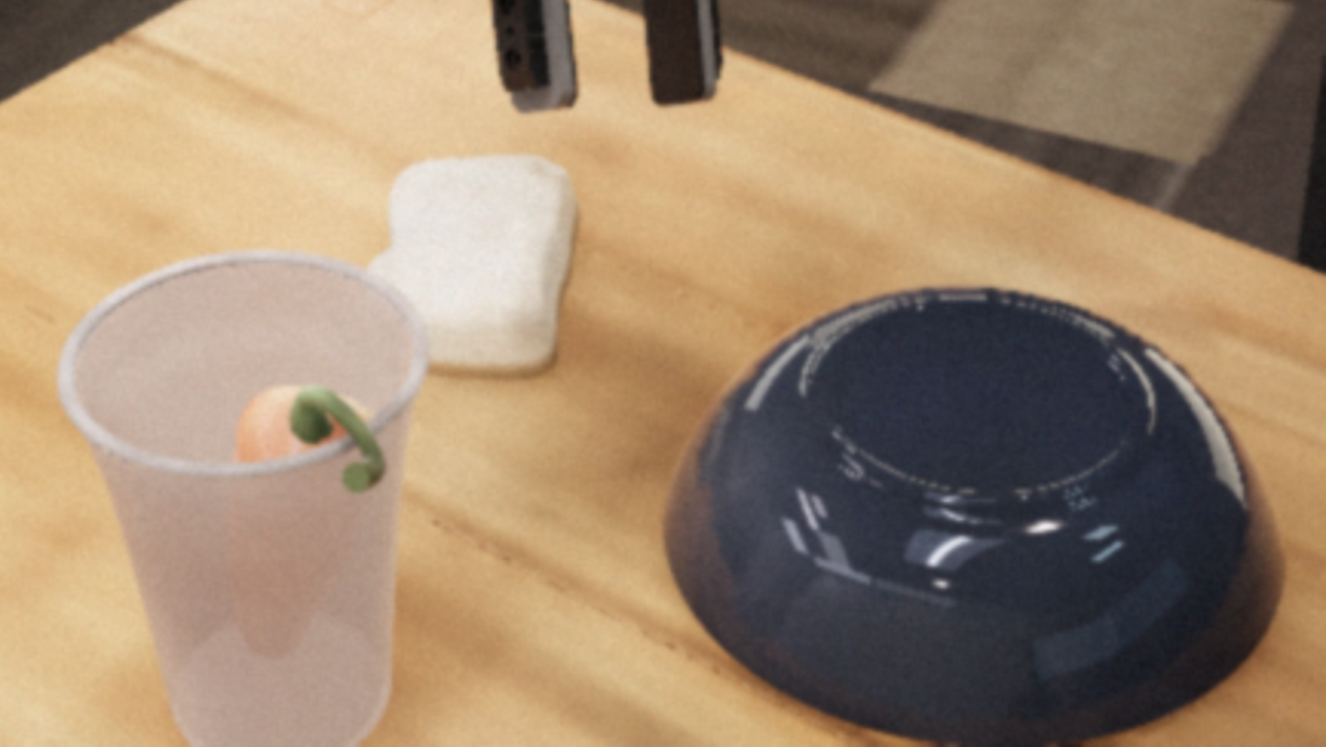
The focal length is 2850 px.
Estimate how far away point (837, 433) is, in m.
0.883
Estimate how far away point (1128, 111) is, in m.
2.091
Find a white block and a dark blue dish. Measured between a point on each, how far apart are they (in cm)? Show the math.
White block: pixel (503, 231), depth ~ 103.7 cm
Dark blue dish: pixel (1002, 555), depth ~ 84.4 cm
Gap in the image plane ~ 17.6 cm
Depth gap = 103.7 - 84.4 = 19.3 cm
Total distance = sqrt(gap in the image plane**2 + depth gap**2) = sqrt(17.6**2 + 19.3**2) = 26.1 cm
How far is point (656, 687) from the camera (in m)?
0.872
